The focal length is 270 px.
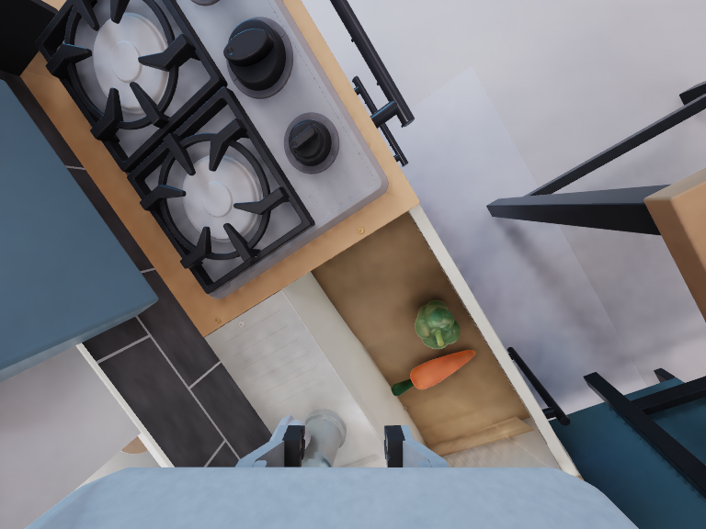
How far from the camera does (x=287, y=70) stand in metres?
0.220

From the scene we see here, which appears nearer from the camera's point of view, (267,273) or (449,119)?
(267,273)

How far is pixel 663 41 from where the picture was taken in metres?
0.584

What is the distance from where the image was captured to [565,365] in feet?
2.496

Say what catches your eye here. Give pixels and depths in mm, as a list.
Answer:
- green bell pepper [433, 335]: 310 mm
- orange carrot [432, 376]: 347 mm
- knob [262, 50]: 205 mm

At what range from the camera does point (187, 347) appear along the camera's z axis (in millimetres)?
286

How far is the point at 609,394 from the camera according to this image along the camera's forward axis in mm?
674

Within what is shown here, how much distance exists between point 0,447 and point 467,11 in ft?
3.181

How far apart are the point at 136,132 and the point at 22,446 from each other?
10.00 inches

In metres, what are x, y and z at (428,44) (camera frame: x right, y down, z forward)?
(0.185, -0.538, 0.661)

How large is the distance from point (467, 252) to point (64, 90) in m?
0.781

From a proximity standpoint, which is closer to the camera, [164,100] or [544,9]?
[164,100]

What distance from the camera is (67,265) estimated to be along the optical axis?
19.4 centimetres

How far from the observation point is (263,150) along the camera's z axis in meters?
0.229

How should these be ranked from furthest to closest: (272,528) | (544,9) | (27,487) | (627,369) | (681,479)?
(627,369) → (544,9) → (681,479) → (27,487) → (272,528)

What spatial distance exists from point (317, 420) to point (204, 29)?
14.96 inches

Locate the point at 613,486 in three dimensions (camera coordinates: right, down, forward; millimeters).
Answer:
(544, 464, 565)

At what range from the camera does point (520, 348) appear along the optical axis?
773mm
